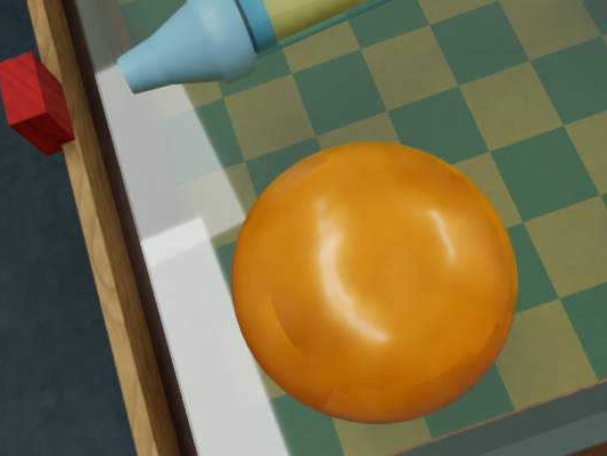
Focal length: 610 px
Input: From the camera's viewpoint, is point (60, 86) closer in than the orange ball at pixel (349, 298)?
Output: No.
Input: From the camera's viewpoint, is point (163, 73) closer in than point (326, 309)?
Output: No.
Input: please estimate depth for point (440, 246)
Output: 14.3 centimeters.
Input: From this vantage point, how far off is point (469, 285)?
Output: 14.3 centimeters.
Input: How far away does point (372, 390) sit from the point where this was shot?
Output: 14.4 centimeters.
